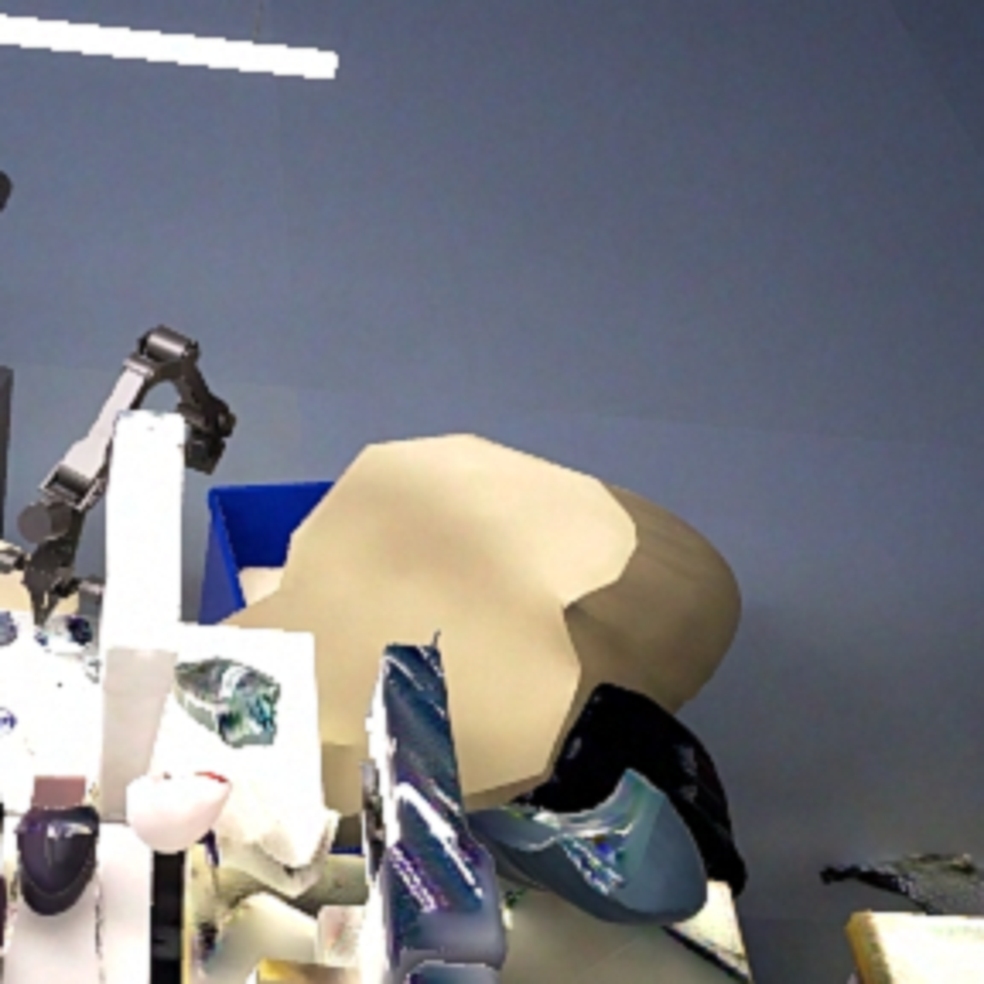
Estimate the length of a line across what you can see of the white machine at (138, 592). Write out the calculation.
Actual size ≈ 57.7 cm
Endpoints: (111, 816), (161, 413)
Size in the image = √((161 − 111)² + (816 − 413)²) = 406 px
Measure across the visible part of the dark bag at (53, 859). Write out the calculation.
Actual size ≈ 9.6 cm
Endpoints: (21, 863), (95, 854)
Size in the image = √((95 − 21)² + (863 − 854)²) = 75 px
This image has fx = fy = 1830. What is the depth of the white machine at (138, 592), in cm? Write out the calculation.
Distance from the camera = focal length × actual size ÷ size in the image = 1830 × 57.7 ÷ 406 = 260.1 cm
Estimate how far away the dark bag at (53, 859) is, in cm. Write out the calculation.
Distance from the camera = focal length × actual size ÷ size in the image = 1830 × 9.6 ÷ 75 = 234.2 cm
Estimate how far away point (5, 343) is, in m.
4.55
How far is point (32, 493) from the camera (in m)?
4.17
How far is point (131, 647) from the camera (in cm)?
238.1
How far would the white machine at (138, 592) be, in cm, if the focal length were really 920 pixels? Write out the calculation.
Distance from the camera = focal length × actual size ÷ size in the image = 920 × 57.7 ÷ 406 = 130.7 cm
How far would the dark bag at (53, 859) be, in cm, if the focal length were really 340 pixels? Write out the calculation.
Distance from the camera = focal length × actual size ÷ size in the image = 340 × 9.6 ÷ 75 = 43.5 cm
